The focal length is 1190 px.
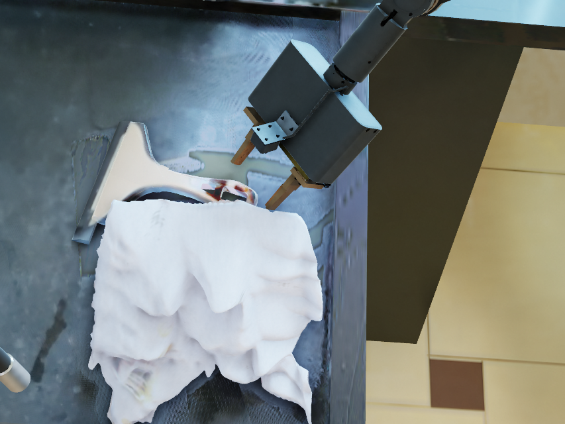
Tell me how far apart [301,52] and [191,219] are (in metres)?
0.222

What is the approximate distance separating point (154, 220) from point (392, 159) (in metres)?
0.585

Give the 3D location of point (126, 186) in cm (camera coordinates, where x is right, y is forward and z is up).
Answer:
(-17.8, 136.4, 2.9)

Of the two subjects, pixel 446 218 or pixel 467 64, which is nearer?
pixel 467 64

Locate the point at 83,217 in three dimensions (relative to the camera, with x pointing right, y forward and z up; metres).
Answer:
(-0.225, 1.349, -0.006)

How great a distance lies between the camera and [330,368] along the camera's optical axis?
4.106 ft

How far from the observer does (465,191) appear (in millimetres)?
1867

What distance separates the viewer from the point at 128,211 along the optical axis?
1.317m

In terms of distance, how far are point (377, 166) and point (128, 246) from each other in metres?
0.633

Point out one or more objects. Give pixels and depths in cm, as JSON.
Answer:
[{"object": "squeegee", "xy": [123, 161], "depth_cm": 138.4}, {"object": "white cloth", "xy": [250, 269], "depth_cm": 127.0}, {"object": "black tap spout", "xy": [7, 366], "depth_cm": 108.7}]

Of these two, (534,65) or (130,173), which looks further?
(534,65)

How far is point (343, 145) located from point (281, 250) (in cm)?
13.3

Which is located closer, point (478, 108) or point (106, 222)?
point (106, 222)

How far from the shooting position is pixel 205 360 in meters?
1.257

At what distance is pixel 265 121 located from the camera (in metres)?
1.344

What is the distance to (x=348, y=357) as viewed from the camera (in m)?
1.254

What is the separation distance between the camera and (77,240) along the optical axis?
1.333 meters

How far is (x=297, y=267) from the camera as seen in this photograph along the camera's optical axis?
50.64 inches
